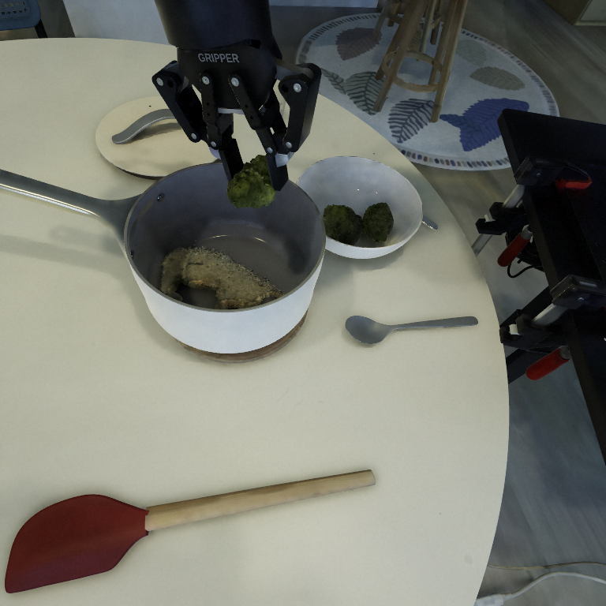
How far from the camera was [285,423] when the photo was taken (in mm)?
423

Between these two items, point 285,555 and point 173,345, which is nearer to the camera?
point 285,555

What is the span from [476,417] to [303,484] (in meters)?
0.213

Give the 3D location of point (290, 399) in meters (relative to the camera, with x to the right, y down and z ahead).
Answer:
(-0.013, 0.106, 0.437)

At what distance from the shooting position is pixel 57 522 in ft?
1.119

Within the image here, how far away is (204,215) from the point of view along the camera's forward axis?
1.656ft

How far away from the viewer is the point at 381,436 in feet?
1.403

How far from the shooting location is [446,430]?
0.440 meters

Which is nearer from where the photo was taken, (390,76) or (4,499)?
(4,499)

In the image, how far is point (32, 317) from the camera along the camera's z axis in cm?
45.2

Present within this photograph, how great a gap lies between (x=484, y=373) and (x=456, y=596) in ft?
0.765

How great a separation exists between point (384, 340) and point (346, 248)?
12.3 cm

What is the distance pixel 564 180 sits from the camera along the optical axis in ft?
1.757

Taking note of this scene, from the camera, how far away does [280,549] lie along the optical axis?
1.186 feet

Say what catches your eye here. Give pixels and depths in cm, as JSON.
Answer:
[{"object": "broccoli floret", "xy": [243, 185], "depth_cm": 34.6}, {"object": "spatula", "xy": [79, 544], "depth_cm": 33.2}, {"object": "pot", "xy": [247, 233], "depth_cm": 52.7}]

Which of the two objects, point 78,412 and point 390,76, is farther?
point 390,76

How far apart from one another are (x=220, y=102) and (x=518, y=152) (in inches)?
19.13

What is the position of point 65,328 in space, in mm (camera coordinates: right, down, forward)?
(-268, 29, 450)
